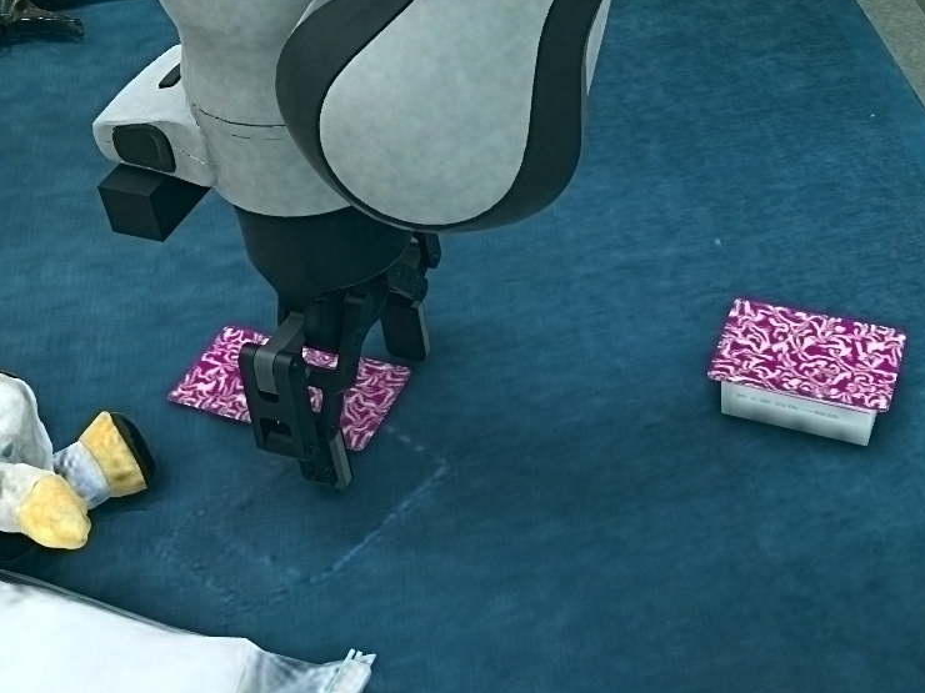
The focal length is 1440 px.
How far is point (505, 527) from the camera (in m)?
0.66
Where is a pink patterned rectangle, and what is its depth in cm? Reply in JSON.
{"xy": [201, 393], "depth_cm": 73.3}
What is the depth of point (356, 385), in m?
0.73
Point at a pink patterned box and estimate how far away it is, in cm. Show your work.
Location: (768, 330)
Edges: (721, 337), (897, 372)
Size in pixels = sqrt((897 - 721)^2 + (372 - 337)^2) = 179 px
Real size: about 8.7 cm
Depth = focal length * real size / size in pixels = 1440 * 8.7 / 179 = 70.0 cm
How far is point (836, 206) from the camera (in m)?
0.83
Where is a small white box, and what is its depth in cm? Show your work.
Location: (735, 401)
Edges: (721, 399), (872, 428)
Size in pixels = sqrt((872 - 721)^2 + (428 - 399)^2) = 154 px
Real size: about 7.4 cm
Depth = focal length * real size / size in pixels = 1440 * 7.4 / 154 = 69.2 cm
